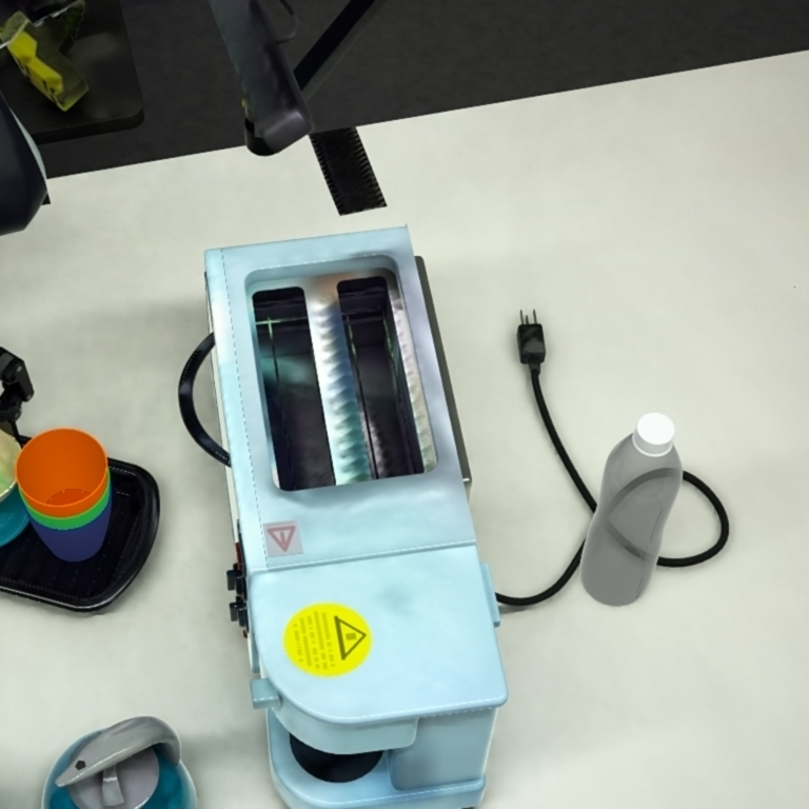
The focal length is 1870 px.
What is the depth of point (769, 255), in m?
1.84
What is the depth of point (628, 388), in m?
1.75
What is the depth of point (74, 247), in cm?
185.7
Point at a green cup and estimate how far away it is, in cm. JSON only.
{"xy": [84, 517], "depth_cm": 157.4}
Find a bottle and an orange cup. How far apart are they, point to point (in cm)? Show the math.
Bottle: at (627, 556), depth ≈ 155.1 cm
Orange cup: at (44, 479), depth ≈ 162.6 cm
Offset in the image plane ≈ 49.6 cm
Depth offset = 162.6 - 155.1 = 7.5 cm
Total distance = √(offset in the image plane² + depth offset²) = √(49.6² + 7.5²) = 50.2 cm
